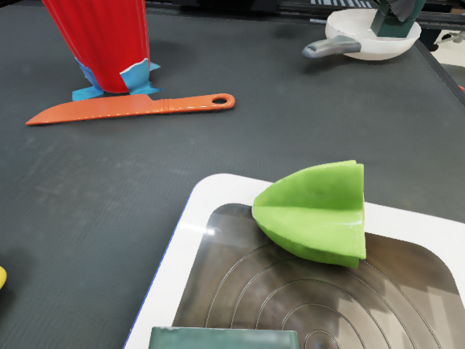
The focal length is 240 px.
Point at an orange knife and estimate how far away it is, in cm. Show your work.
Pixel: (136, 104)
Endpoints: (38, 113), (233, 97)
Span in the image = sqrt((233 - 38)**2 + (113 - 97)**2) = 196 px
True span ~ 19.3 cm
Depth = focal length * true span / span in the image = 240 * 19.3 / 196 = 23.6 cm
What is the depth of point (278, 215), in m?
0.099
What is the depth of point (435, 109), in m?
0.253
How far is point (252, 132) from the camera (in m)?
0.224
